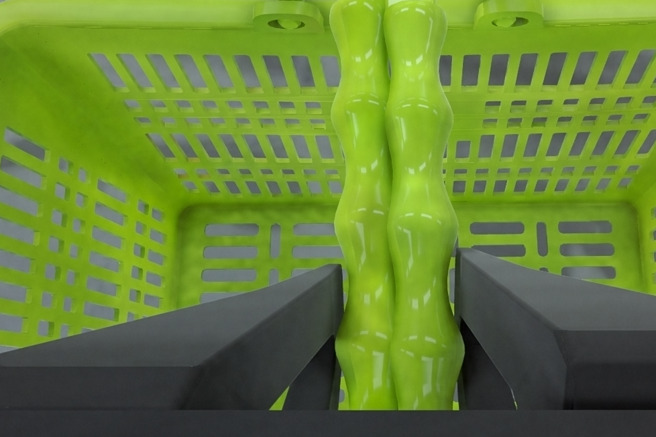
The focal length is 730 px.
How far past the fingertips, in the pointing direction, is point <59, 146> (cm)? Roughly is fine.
20 centimeters
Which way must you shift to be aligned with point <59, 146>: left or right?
left
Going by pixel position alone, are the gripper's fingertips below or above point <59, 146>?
below
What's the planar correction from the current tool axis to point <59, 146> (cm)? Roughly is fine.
left: 16 centimeters, down: 4 centimeters
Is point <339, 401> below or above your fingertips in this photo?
below
